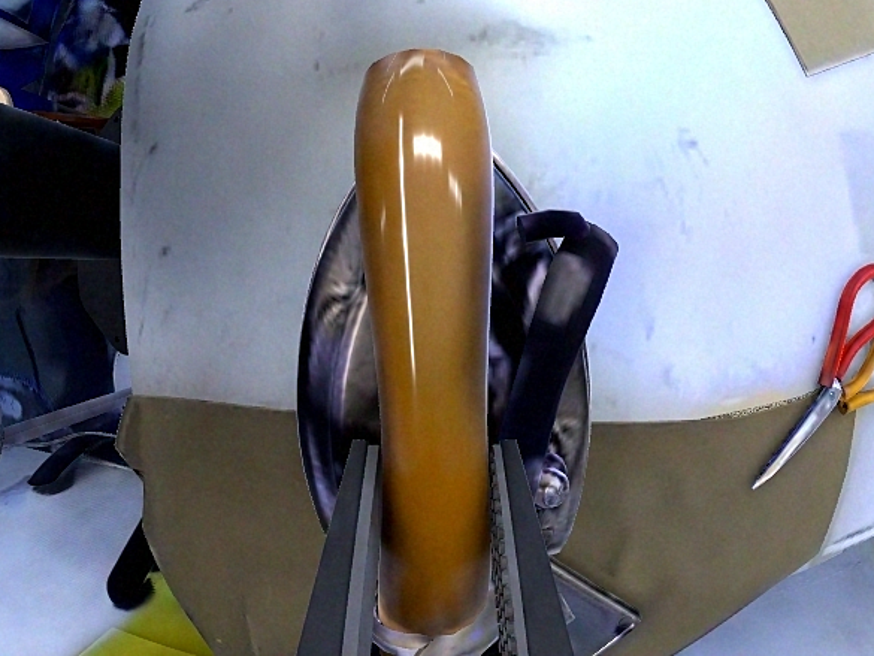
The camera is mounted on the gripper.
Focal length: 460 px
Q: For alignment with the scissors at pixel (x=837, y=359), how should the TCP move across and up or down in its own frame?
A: Right by 28.0 centimetres, down by 4.6 centimetres
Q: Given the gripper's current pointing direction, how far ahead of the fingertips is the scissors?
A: 9.4 centimetres
